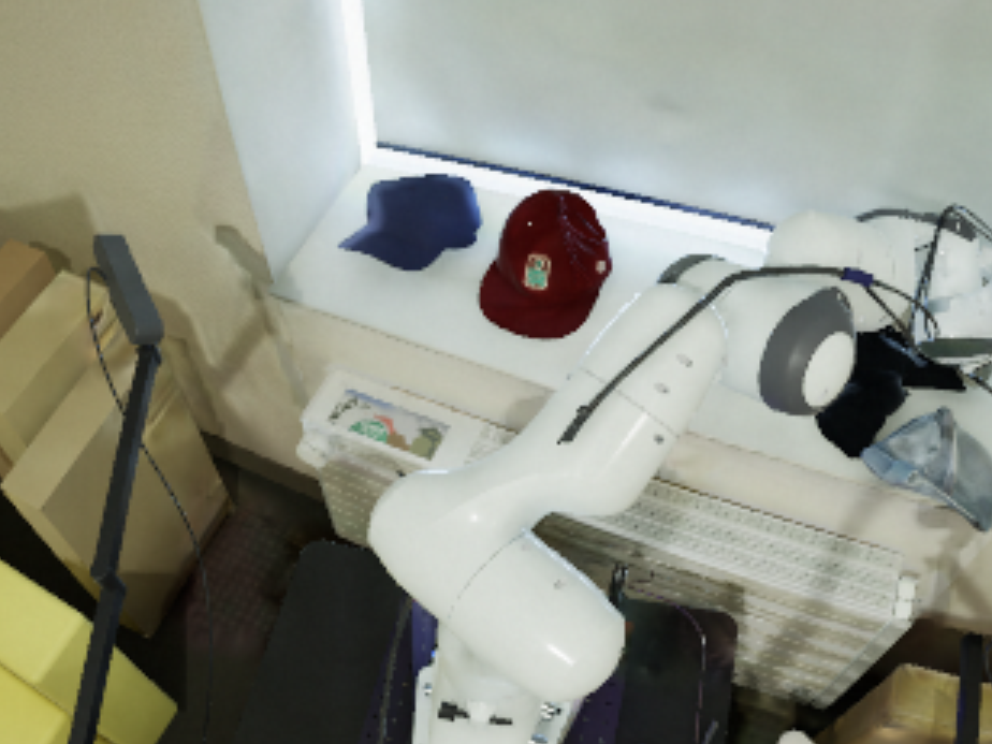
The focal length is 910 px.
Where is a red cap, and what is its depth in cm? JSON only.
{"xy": [565, 227], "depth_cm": 145.6}
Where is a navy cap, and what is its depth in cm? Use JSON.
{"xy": [410, 233], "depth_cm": 149.3}
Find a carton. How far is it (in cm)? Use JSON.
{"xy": [37, 362], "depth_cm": 153.9}
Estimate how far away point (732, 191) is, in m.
1.452
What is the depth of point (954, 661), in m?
1.421
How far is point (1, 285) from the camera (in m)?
1.641
